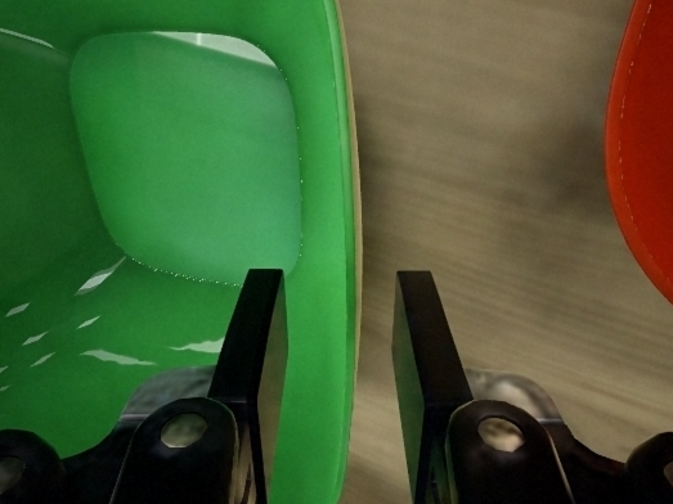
Q1. Measure how far the surface at (x=362, y=192) and the surface at (x=251, y=334) are from each other. Give it in cm.
A1. Taking depth into account, the surface at (x=362, y=192) and the surface at (x=251, y=334) are 11.7 centimetres apart.

Q2. Compare the depth of the surface at (x=645, y=8) and the surface at (x=362, y=192). Which is farther?
A2. In this photo, of the surface at (x=645, y=8) and the surface at (x=362, y=192), the more distant one is the surface at (x=362, y=192).

Q3. Distance from camera to the surface at (x=597, y=311) minus distance to the surface at (x=433, y=373): what is it? Give it in cm.
A3. The range offset of the surface at (x=597, y=311) beyond the surface at (x=433, y=373) is 10.5 centimetres.

Q4. Give me the depth of the surface at (x=220, y=28). Give it in cm.
A4. The surface at (x=220, y=28) is at a depth of 16.9 centimetres.

